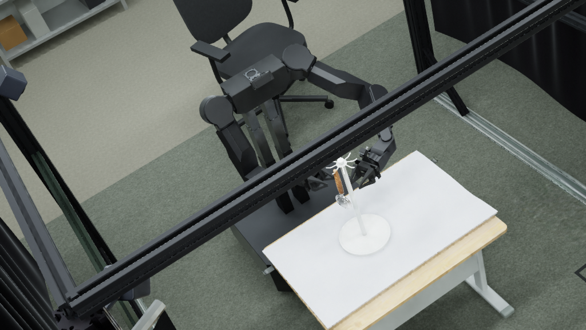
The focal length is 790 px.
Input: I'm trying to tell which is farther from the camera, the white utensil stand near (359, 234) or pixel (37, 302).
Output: Pixel (37, 302)
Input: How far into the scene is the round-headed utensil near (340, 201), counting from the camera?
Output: 2.96 m
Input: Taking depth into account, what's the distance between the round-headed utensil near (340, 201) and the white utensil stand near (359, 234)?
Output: 0.25 m
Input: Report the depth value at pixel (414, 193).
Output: 3.24 m
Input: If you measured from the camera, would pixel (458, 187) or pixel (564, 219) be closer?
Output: Pixel (458, 187)
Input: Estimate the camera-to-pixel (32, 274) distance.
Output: 4.09 m
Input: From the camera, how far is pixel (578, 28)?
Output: 3.08 m
